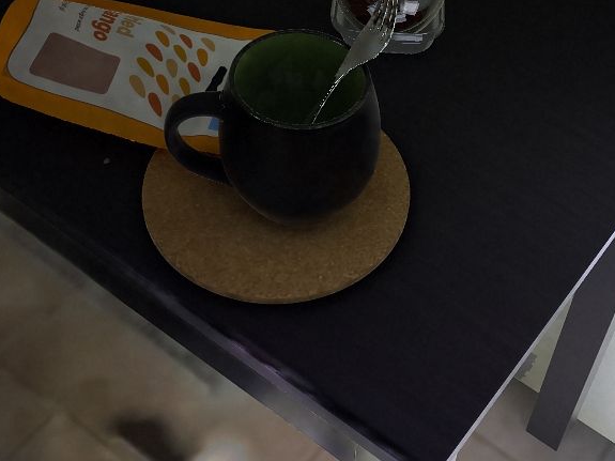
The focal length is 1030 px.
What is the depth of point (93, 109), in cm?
72.6
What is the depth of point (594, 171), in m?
0.763
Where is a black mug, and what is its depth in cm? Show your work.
Position in the image: (267, 148)
Edges: (231, 63), (346, 207)
Apparent span = √((346 − 231)² + (207 − 63)²) = 184 px
Physical span ≈ 11.7 cm
Distance from the camera = focal length × physical span / apparent span = 1030 × 11.7 / 184 = 65.5 cm
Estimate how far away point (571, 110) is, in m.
0.802
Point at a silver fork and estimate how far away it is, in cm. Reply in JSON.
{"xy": [367, 42], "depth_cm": 64.3}
